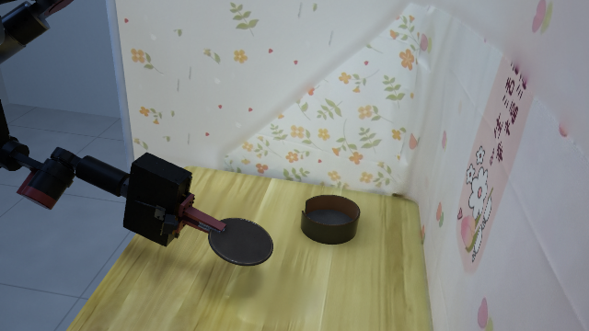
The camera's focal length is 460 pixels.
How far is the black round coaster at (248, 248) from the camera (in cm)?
77.4
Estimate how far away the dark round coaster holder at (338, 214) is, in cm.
93.6
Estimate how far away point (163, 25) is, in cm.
100.0
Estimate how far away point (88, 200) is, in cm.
222.3
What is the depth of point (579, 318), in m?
0.32
